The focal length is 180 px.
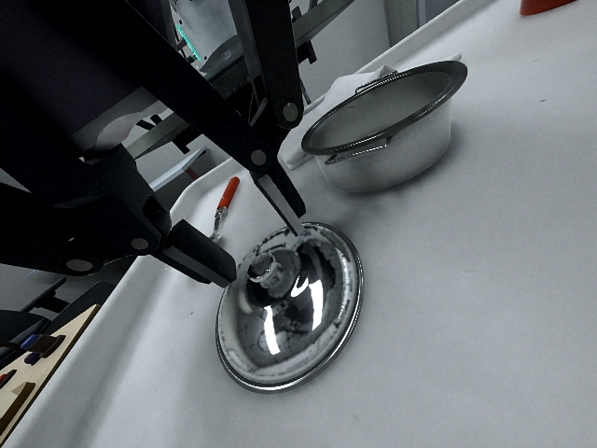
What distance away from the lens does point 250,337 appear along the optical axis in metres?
0.081

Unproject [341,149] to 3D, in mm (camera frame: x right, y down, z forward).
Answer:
(23, -40, 97)

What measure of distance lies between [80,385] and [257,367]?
12.9cm

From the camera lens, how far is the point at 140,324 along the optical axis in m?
0.149

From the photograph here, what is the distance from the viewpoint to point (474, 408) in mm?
47

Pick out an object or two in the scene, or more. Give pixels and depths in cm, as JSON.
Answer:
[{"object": "small silver lid", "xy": [296, 330], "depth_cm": 7.4}, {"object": "red-handled utensil", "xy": [224, 200], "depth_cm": 23.1}, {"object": "silver pot", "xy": [356, 133], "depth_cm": 17.1}]

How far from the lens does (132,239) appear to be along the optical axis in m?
0.064

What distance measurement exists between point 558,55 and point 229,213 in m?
0.296

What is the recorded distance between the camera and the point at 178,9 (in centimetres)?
40.7

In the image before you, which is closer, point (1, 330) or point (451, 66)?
point (451, 66)

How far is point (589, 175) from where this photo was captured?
0.223 ft

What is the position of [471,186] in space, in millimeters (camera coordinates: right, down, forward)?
(85, -19, 88)

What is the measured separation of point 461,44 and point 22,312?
2057 millimetres

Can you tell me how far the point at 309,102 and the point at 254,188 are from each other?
31.2 cm

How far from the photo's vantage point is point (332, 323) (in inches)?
2.81

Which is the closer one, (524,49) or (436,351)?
(436,351)

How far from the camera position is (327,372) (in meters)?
0.067
